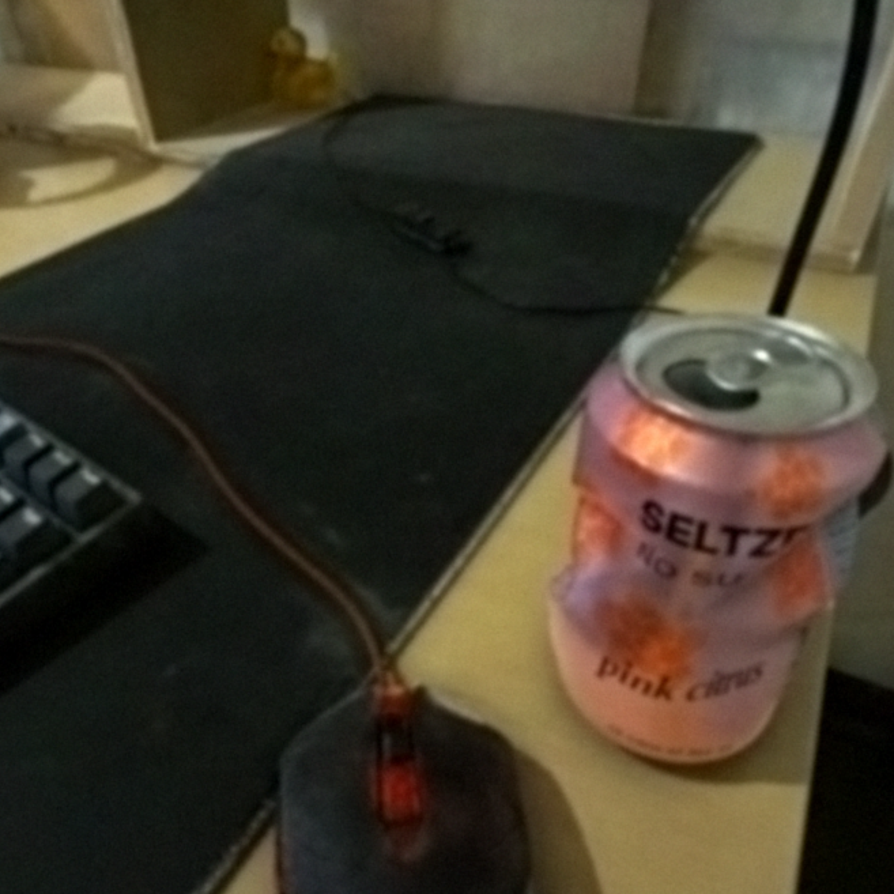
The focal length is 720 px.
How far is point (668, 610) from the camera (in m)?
0.172
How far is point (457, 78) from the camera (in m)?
0.739
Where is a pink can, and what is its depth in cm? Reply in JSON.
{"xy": [706, 534], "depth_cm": 15.5}
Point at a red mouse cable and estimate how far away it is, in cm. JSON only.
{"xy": [176, 421], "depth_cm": 34.8}
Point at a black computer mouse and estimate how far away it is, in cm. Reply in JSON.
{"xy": [417, 788], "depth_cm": 18.7}
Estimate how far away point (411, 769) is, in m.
0.188
